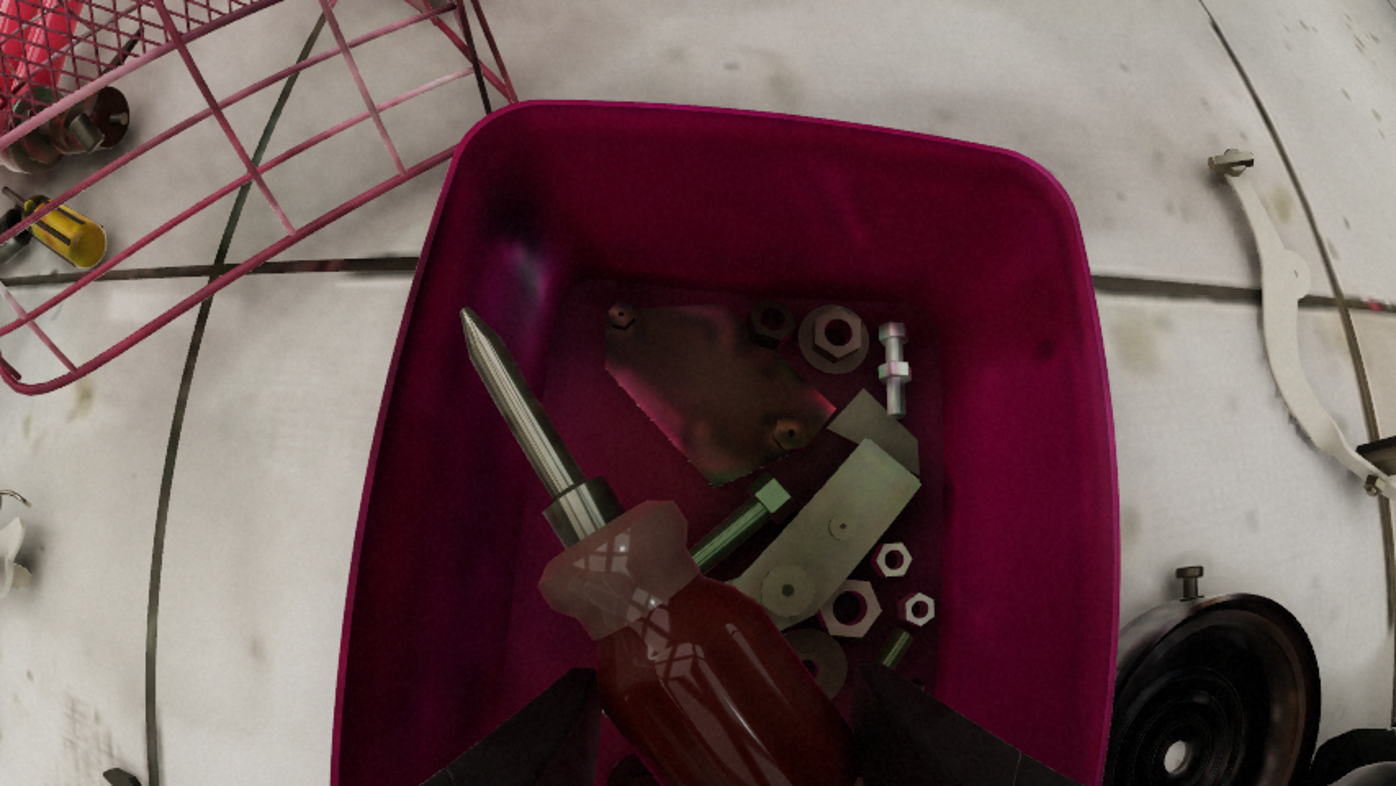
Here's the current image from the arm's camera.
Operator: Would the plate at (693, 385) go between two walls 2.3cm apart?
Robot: No.
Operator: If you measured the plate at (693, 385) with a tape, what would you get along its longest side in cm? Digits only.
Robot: 6.2
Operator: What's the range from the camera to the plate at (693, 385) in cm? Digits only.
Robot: 17.7
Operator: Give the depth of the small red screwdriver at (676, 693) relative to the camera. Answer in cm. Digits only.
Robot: 7.4
